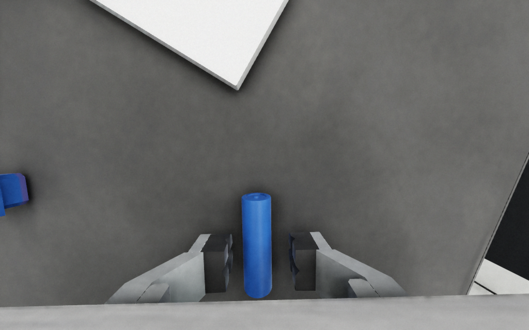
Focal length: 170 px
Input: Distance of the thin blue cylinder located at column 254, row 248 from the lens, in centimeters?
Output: Depth: 8.2 cm.
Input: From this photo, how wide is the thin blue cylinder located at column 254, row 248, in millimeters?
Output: Around 14 mm, I'd say.
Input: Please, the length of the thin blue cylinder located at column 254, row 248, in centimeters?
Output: Maybe 5.1 cm.
